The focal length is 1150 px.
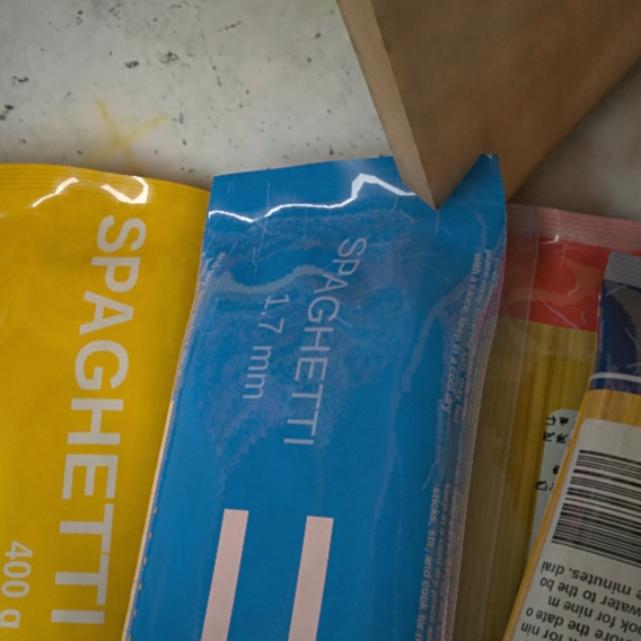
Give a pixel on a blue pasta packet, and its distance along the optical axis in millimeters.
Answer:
(263, 470), 250 millimeters

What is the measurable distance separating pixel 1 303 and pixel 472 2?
6.06 inches

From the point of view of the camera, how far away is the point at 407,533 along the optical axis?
0.24 meters

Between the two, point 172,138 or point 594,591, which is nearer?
point 594,591

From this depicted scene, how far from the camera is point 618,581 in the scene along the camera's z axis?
22.8cm

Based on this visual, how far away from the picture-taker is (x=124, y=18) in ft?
1.15

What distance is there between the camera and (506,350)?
10.79 inches

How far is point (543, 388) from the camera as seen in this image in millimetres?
269

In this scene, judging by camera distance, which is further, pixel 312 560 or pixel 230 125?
pixel 230 125

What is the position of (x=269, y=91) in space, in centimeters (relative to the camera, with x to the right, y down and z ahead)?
(-1.5, -6.5, 33.2)

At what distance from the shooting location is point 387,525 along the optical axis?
238 mm

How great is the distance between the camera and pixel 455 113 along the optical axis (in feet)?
0.80

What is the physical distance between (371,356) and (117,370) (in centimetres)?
7.7

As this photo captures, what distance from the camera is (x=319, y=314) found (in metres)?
0.26

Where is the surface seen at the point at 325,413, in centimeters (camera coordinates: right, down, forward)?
(0.1, 2.0, 25.0)

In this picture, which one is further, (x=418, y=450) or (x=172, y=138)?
(x=172, y=138)

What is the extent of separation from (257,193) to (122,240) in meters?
0.04

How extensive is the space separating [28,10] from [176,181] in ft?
0.26
